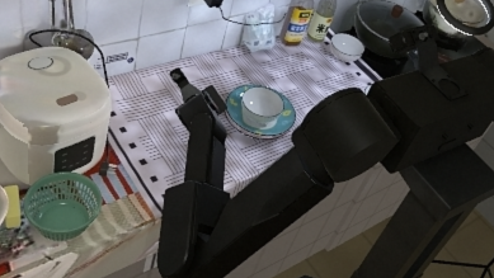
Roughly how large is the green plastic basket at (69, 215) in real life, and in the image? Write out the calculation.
Physical size ~ 15.1 cm
Opposite edges: (36, 229), (88, 177)
Apparent size = sqrt((88 - 36)**2 + (229 - 177)**2) = 74 px
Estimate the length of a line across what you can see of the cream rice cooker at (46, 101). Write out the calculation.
Physical size ~ 28.0 cm
Opposite edges: (33, 49), (63, 171)
Apparent size = sqrt((63 - 33)**2 + (171 - 49)**2) = 126 px
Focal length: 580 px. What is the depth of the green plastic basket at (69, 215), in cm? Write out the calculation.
Depth = focal length * physical size / apparent size = 580 * 15.1 / 74 = 118.4 cm
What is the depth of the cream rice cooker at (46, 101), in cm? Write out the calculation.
Depth = focal length * physical size / apparent size = 580 * 28.0 / 126 = 128.9 cm
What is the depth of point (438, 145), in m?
1.010
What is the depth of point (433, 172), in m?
1.005
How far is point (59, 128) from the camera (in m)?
1.166
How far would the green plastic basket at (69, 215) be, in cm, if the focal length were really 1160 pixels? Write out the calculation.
Depth = focal length * physical size / apparent size = 1160 * 15.1 / 74 = 236.7 cm
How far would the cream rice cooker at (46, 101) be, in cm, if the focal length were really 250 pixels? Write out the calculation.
Depth = focal length * physical size / apparent size = 250 * 28.0 / 126 = 55.6 cm
